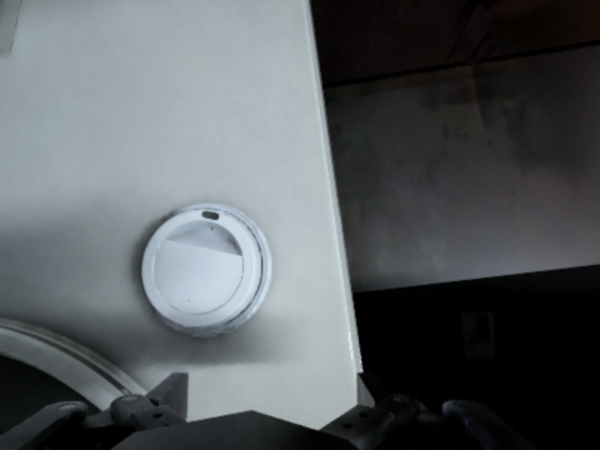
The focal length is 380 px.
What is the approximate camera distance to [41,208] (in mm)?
282

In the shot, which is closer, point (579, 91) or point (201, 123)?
point (201, 123)

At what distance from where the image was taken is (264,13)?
29.5 cm

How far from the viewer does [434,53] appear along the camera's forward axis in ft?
3.38

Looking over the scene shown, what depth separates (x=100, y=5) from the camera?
30.8cm

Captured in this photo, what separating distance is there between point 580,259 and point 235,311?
116.0cm

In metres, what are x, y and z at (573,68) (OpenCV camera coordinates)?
(0.816, -0.469, 1.163)

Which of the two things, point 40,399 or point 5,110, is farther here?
point 5,110

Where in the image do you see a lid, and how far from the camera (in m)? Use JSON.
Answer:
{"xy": [231, 283], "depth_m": 0.243}

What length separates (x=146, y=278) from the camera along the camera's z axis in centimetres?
24.7

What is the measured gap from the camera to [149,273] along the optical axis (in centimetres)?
24.7

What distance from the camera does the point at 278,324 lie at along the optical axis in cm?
25.4

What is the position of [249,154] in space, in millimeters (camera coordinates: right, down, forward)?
(-37, -51, 276)

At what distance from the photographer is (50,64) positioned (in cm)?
30.2

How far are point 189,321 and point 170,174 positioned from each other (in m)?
0.11

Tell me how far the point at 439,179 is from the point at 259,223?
983 mm

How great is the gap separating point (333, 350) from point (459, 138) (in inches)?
42.02

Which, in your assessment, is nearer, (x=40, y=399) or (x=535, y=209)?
(x=40, y=399)
